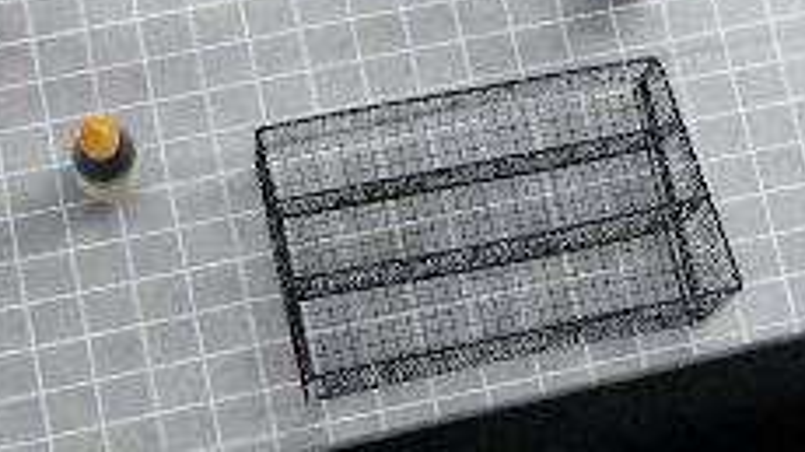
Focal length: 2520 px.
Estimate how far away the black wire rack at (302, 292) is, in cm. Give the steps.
Physical size ≈ 37.7 cm
Edge pixels: (276, 269), (703, 181)
Size in pixels = √((703 − 276)² + (269 − 181)²) = 436 px
Distance = focal length × physical size ÷ size in pixels = 2520 × 37.7 ÷ 436 = 217.9 cm
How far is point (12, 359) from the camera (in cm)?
218.8
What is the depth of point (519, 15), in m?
2.31
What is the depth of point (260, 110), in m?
2.27
